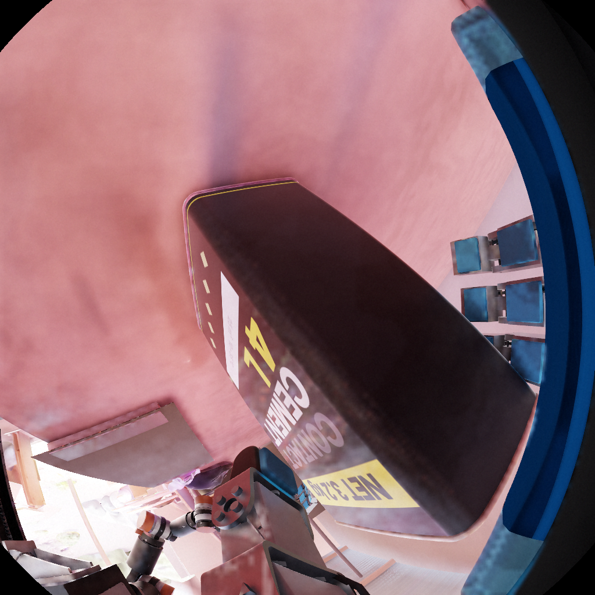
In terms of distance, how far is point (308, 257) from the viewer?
135 mm

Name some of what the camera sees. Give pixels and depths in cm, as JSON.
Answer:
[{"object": "flat rectangular sheet", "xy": [169, 449], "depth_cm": 45.2}]

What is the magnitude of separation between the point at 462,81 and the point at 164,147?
1.161 ft

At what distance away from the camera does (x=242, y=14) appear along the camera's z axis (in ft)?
0.284

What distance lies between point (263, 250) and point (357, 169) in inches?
6.71

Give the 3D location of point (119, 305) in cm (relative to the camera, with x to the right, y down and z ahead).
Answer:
(-14.8, 0.7, 18.7)

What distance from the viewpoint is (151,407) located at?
0.318m

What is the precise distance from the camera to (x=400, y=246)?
44.8 cm

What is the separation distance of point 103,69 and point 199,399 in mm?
444

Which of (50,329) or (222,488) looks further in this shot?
(50,329)

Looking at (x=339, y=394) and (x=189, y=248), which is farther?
(x=189, y=248)

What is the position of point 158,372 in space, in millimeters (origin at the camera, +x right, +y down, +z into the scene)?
(-169, 91, 284)

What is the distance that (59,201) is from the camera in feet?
0.345

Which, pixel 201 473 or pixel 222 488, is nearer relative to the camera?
pixel 222 488

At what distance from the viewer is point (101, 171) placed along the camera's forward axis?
11.3 centimetres

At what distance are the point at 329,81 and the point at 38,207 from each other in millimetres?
214

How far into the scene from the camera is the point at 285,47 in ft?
0.383

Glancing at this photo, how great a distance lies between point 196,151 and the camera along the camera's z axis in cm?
14.4
